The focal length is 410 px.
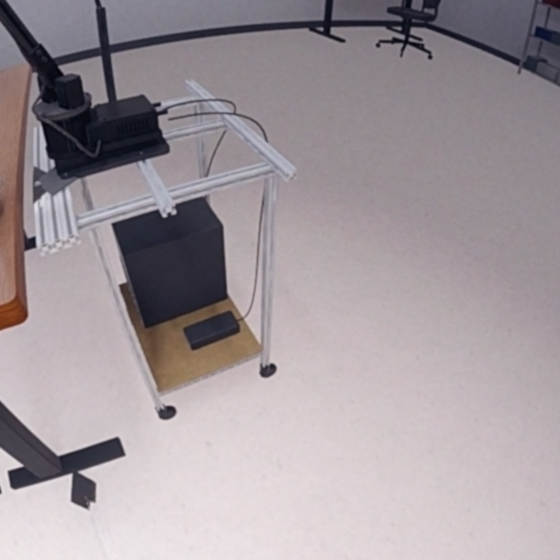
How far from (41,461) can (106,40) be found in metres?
0.974

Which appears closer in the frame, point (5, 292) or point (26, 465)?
point (5, 292)

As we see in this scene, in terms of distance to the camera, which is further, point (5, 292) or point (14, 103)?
point (14, 103)

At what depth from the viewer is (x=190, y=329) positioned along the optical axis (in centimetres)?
102.5

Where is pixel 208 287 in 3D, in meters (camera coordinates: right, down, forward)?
(-0.189, 0.022, 1.072)

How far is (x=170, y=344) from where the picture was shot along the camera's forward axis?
3.388ft

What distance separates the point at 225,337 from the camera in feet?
3.440

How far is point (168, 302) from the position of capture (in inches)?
40.57

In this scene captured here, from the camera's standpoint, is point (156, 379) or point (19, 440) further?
point (156, 379)

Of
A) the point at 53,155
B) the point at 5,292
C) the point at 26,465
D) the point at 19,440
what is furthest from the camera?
the point at 26,465

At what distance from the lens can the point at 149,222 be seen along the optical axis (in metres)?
0.946

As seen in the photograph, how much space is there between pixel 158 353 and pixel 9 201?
575 millimetres

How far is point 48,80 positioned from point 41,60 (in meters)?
0.039

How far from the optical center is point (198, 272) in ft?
3.333

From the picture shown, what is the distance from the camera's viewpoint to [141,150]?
628mm

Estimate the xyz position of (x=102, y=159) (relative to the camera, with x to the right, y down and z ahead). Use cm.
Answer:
(-29.1, -19.2, 60.4)

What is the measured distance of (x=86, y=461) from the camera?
0.924 m

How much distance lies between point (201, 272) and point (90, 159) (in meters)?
0.475

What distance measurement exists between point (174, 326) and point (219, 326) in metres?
0.133

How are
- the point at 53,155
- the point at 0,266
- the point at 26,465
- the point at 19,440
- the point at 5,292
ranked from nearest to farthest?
the point at 5,292 → the point at 0,266 → the point at 53,155 → the point at 19,440 → the point at 26,465

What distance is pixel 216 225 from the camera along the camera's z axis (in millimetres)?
950

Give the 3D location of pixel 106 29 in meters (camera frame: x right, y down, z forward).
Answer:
(-0.359, -0.508, 0.678)

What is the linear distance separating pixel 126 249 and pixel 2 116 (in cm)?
46.7
